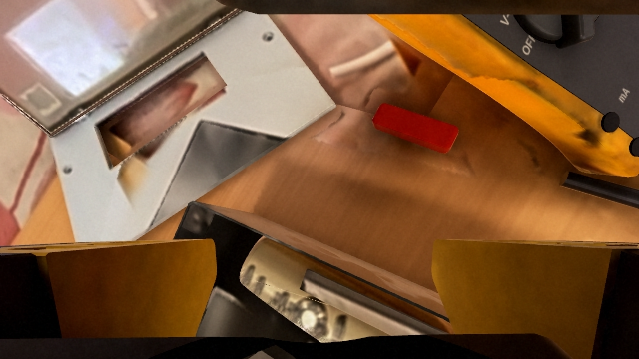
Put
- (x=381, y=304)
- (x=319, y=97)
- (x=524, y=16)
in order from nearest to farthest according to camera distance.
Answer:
1. (x=524, y=16)
2. (x=381, y=304)
3. (x=319, y=97)

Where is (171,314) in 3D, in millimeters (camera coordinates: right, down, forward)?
(-36, 33, 66)

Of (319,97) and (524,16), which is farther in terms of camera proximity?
(319,97)

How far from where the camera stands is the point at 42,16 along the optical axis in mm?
248

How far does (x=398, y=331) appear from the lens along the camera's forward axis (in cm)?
13.8

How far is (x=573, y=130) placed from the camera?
12.3cm

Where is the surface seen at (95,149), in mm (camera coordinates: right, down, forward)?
(-216, -29, 265)

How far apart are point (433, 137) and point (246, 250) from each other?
15.1cm

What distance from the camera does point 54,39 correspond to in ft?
0.830

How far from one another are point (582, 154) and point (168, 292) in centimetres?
18.1

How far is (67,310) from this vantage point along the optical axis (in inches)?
1.52

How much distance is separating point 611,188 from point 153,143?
31.6 cm

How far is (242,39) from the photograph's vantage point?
0.245 metres

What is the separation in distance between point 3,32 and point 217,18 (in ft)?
0.652

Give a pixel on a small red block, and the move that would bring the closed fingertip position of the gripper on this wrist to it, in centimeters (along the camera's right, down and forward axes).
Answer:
(432, 138), offset (6.9, -5.2, 7.6)

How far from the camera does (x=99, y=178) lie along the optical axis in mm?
255

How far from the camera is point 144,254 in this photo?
0.056 metres

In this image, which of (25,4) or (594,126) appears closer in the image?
(594,126)
